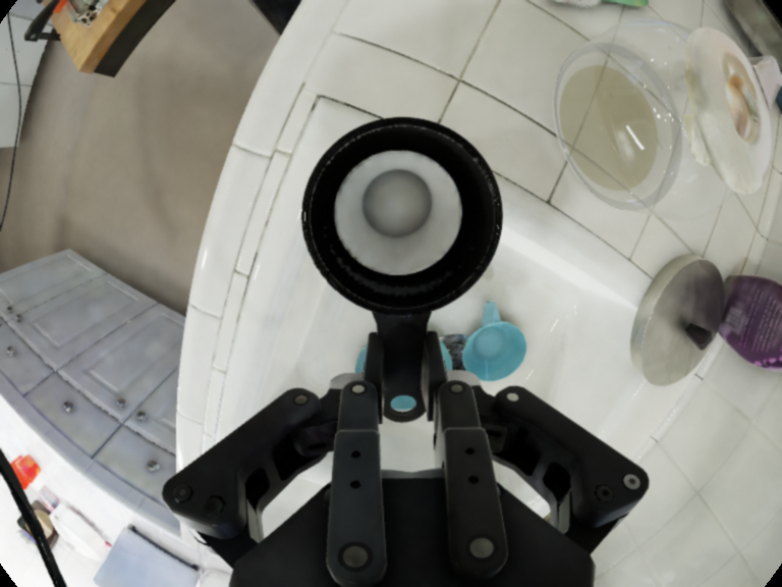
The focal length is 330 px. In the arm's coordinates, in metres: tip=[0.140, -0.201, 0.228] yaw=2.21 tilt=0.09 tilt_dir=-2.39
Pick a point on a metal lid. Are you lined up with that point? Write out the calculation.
Metal lid: pixel (691, 282)
Going straight down, the gripper lands at: (397, 239)
Error right in the picture ≈ 0.311 m
Error up in the picture ≈ 0.008 m, ignoring height (the point only appears below the landing spot because of the viewpoint)
Picture right, in the arm's axes = (cos(yaw), sin(yaw)) = (cos(2.21), sin(2.21)) = (-0.597, 0.803)
Picture up, in the arm's axes = (-sin(yaw), cos(yaw)) = (-0.803, -0.597)
Move = error right · picture right + error up · picture up = 0.311 · (-0.597, 0.803) + 0.008 · (-0.803, -0.597) = (-0.192, 0.245) m
Goal = tip + move = (0.140, -0.201) + (-0.192, 0.245) = (-0.052, 0.044) m
Length of the move = √((-0.192)² + 0.245²) = 0.311 m
Lined up (within 0.02 m)? 0.311 ≥ 0.02, so no
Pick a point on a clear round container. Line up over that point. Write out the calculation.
Clear round container: pixel (682, 122)
Going straight down, the gripper lands at: (397, 239)
Error right in the picture ≈ 0.148 m
Error up in the picture ≈ 0.125 m
Picture right, in the arm's axes = (cos(yaw), sin(yaw)) = (cos(2.21), sin(2.21)) = (-0.597, 0.803)
Picture up, in the arm's axes = (-sin(yaw), cos(yaw)) = (-0.803, -0.597)
Move = error right · picture right + error up · picture up = 0.148 · (-0.597, 0.803) + 0.125 · (-0.803, -0.597) = (-0.189, 0.044) m
Goal = tip + move = (0.140, -0.201) + (-0.189, 0.044) = (-0.049, -0.157) m
Length of the move = √((-0.189)² + 0.044²) = 0.194 m
Lined up to begin with (within 0.02 m)? 0.194 ≥ 0.02, so no
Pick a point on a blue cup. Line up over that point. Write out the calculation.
Blue cup: pixel (485, 353)
Going straight down, the gripper lands at: (397, 239)
Error right in the picture ≈ 0.143 m
Error up in the picture ≈ -0.178 m
Picture right, in the arm's axes = (cos(yaw), sin(yaw)) = (cos(2.21), sin(2.21)) = (-0.597, 0.803)
Picture up, in the arm's axes = (-sin(yaw), cos(yaw)) = (-0.803, -0.597)
Move = error right · picture right + error up · picture up = 0.143 · (-0.597, 0.803) + (-0.178) · (-0.803, -0.597) = (0.058, 0.221) m
Goal = tip + move = (0.140, -0.201) + (0.058, 0.221) = (0.198, 0.020) m
Length of the move = √(0.058² + 0.221²) = 0.228 m
Lined up to begin with (within 0.02 m)? 0.228 ≥ 0.02, so no
